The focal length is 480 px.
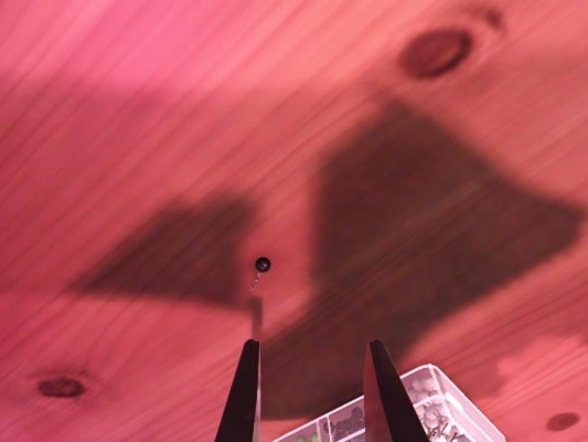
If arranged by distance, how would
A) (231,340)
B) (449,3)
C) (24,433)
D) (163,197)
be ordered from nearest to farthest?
(449,3)
(163,197)
(231,340)
(24,433)

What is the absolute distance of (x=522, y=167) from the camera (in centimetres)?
12.7

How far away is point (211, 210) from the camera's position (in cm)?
12.8

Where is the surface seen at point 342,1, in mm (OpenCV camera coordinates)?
(10, -46, 102)

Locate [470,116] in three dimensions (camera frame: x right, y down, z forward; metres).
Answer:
(0.043, -0.025, 0.118)

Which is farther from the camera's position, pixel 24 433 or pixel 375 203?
pixel 24 433

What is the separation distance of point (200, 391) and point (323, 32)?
127mm

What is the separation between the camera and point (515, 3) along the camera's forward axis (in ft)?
0.343

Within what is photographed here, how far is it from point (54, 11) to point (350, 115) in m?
0.068

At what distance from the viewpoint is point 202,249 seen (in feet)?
0.443

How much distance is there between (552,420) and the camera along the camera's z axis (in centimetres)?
19.2

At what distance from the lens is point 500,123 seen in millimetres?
120

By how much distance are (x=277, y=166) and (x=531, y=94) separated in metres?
0.063

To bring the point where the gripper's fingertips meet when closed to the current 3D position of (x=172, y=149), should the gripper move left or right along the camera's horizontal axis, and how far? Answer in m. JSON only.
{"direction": "left", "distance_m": 0.034}

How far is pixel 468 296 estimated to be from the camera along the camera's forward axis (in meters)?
0.152

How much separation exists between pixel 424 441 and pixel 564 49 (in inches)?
3.55

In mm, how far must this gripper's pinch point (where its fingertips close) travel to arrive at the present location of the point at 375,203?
47

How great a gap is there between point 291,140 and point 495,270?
0.248 feet

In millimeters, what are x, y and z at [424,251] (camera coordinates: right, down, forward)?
(38, 9, 141)

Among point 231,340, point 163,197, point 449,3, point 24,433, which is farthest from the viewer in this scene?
point 24,433

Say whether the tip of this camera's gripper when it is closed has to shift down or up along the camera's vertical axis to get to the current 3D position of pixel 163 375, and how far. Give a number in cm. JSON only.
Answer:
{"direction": "down", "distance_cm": 2.4}

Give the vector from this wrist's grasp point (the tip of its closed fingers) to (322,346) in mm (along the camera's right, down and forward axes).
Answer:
(5, 12, 57)

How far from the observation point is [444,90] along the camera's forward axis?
11.4cm

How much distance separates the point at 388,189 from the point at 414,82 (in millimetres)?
29

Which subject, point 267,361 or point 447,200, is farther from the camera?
point 267,361

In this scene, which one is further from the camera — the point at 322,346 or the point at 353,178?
the point at 322,346

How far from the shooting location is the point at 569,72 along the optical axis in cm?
11.4
